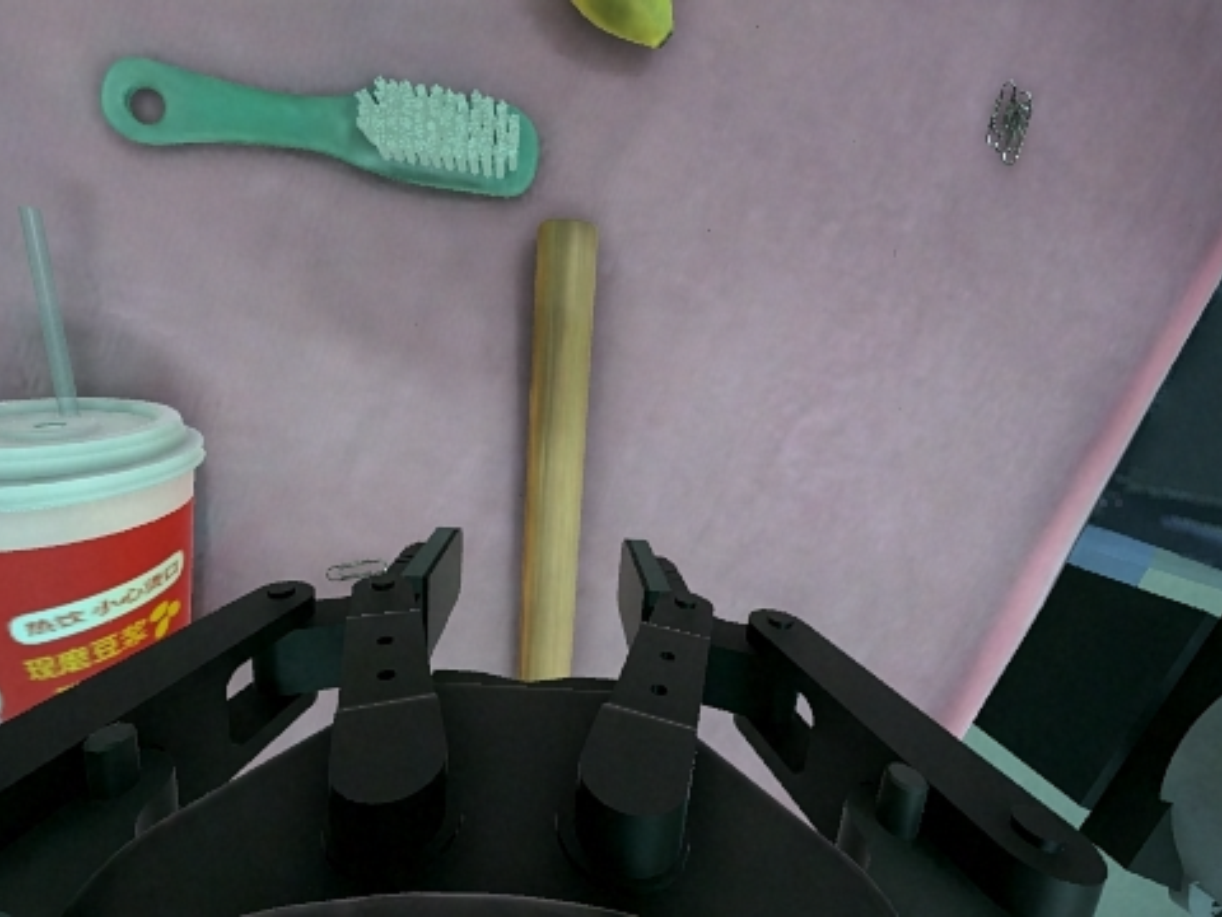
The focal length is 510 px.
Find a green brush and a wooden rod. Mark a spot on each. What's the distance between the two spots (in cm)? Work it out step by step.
Green brush: at (248, 115), depth ≈ 20.5 cm
Wooden rod: at (543, 510), depth ≈ 22.4 cm
Difference across the image ≈ 19.8 cm
Depth difference = 22.4 − 20.5 = 1.9 cm
Straight-line distance = √(difference across the image² + depth difference²) = √(19.8² + 1.9²) = 19.9 cm
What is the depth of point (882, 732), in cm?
7.5
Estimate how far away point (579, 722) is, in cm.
7.4
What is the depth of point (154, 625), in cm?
19.6
